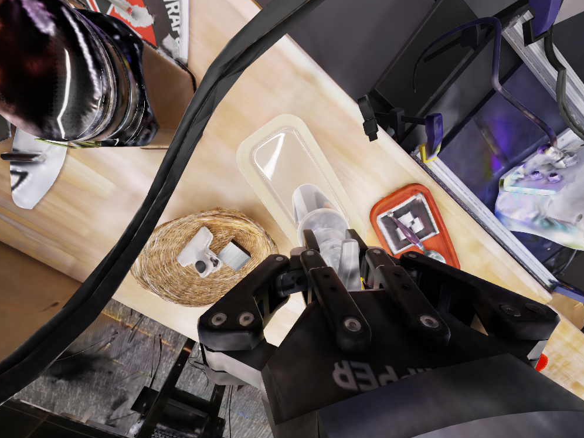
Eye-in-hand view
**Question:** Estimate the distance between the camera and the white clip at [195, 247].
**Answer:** Around 35.9 cm.

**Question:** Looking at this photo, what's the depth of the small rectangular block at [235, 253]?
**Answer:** Looks like 36.3 cm.

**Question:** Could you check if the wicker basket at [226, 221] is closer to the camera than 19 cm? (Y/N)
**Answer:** N.

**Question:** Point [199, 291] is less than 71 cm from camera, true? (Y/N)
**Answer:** Y.

